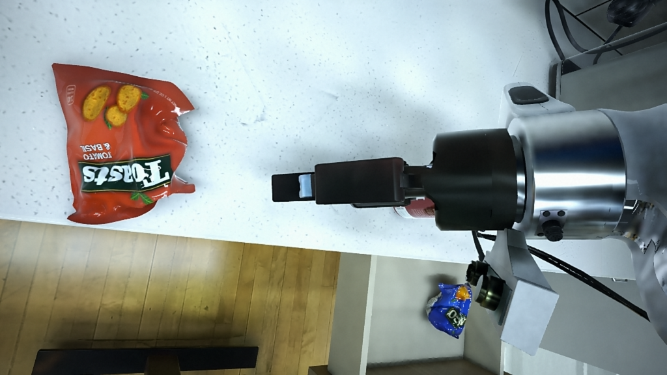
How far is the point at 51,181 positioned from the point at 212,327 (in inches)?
39.29

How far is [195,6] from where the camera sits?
0.380 meters

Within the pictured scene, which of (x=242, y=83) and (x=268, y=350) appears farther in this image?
(x=268, y=350)

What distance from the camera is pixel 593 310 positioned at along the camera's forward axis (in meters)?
1.350

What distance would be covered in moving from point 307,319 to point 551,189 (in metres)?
1.278

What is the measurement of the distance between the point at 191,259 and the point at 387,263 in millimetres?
759

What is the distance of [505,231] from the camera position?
0.225m

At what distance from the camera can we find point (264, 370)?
4.042ft

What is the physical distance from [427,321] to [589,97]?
22.35 inches

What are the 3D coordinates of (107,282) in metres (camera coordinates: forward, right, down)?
(1.020, -0.699, 0.293)

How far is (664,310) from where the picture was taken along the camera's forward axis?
0.536 feet

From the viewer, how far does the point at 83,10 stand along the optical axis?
0.328 m

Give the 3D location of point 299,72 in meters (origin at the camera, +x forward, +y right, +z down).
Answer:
(0.440, -0.045, -0.154)

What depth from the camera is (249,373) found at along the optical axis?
3.957ft

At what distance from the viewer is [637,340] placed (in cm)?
121.8

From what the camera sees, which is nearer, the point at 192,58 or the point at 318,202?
the point at 318,202

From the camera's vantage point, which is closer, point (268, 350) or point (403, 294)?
point (403, 294)
